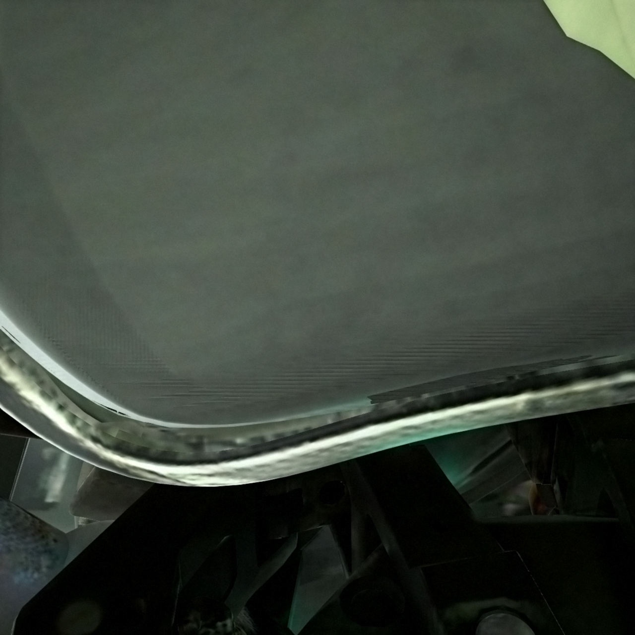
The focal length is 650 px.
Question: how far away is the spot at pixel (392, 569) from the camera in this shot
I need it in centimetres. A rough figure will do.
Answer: ~9 centimetres

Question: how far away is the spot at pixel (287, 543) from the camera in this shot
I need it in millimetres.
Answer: ~122 millimetres

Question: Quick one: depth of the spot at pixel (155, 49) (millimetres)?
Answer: ~52 millimetres

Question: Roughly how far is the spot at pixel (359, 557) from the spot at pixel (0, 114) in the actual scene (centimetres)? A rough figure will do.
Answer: ~8 centimetres

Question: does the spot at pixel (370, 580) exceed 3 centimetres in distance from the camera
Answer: yes

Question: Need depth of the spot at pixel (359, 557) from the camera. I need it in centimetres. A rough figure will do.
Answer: ~10 centimetres

